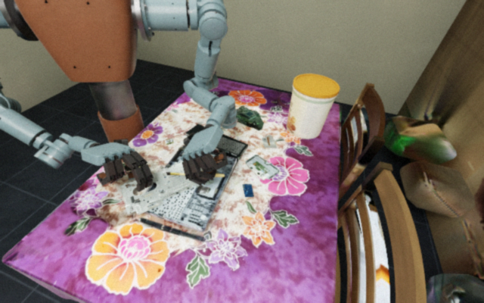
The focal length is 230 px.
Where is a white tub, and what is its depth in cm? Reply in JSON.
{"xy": [311, 107], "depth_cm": 90.2}
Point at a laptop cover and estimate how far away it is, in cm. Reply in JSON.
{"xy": [211, 188], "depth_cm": 77.1}
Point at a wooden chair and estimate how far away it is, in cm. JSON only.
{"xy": [408, 280], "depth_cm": 42.6}
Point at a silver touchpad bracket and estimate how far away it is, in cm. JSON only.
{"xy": [266, 170], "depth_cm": 85.8}
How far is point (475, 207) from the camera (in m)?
1.309
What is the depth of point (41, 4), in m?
0.618
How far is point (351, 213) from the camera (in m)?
0.743
